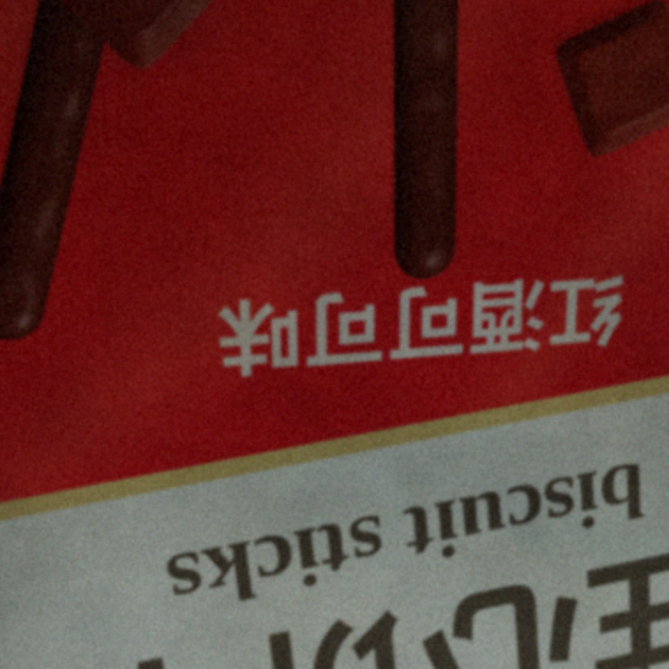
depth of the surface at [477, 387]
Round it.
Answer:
Around 4 inches
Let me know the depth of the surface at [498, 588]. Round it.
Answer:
Around 4 inches
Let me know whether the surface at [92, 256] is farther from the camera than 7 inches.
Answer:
No
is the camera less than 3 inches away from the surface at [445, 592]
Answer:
No
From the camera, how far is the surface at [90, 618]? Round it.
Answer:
Around 4 inches
